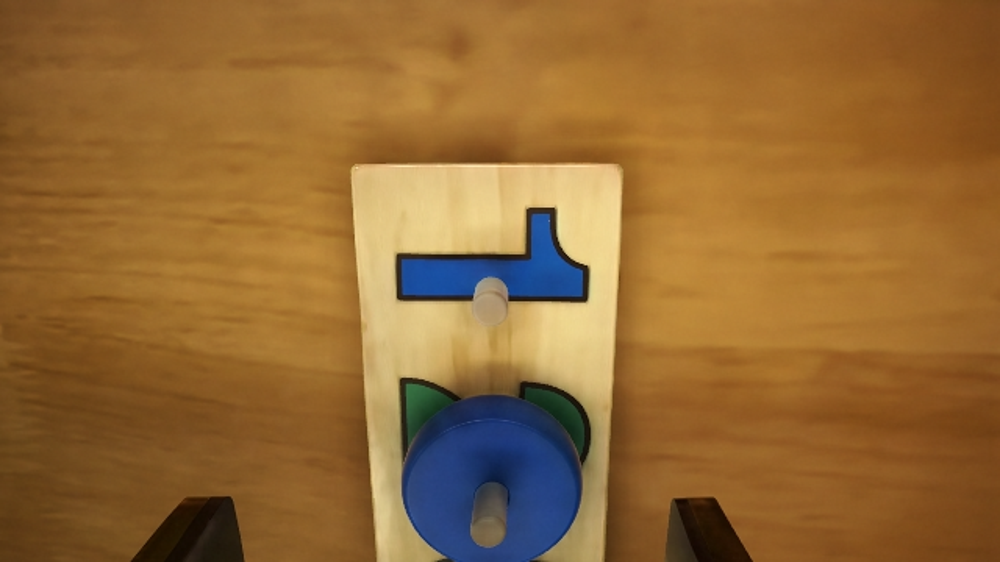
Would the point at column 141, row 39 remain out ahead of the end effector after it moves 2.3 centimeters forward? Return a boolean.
True

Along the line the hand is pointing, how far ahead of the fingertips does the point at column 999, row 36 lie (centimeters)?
3.8 centimeters

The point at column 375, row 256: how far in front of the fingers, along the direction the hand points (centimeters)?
2.5 centimeters

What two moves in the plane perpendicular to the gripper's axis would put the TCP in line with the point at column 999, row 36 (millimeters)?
Right by 109 millimeters, then up by 85 millimeters

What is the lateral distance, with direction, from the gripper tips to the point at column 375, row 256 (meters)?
Left by 0.017 meters

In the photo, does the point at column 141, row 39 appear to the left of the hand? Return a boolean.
True

